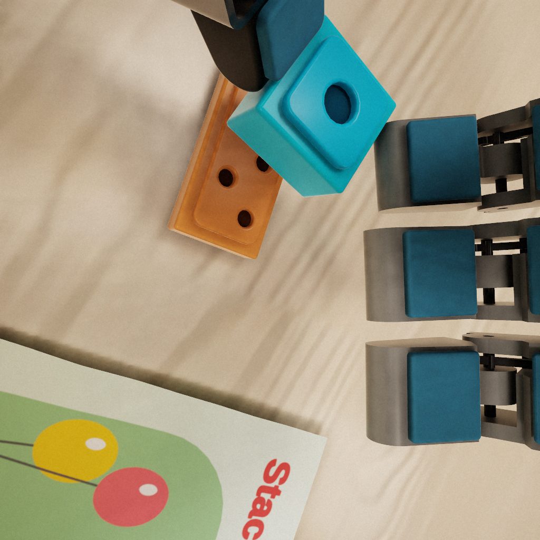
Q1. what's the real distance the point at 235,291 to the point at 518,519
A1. 0.242 m

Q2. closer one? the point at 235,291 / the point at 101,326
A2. the point at 101,326

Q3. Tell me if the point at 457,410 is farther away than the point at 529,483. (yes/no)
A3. no

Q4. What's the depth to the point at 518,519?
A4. 0.269 m

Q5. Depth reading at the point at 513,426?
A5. 0.115 m

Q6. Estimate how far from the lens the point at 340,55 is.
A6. 0.109 m

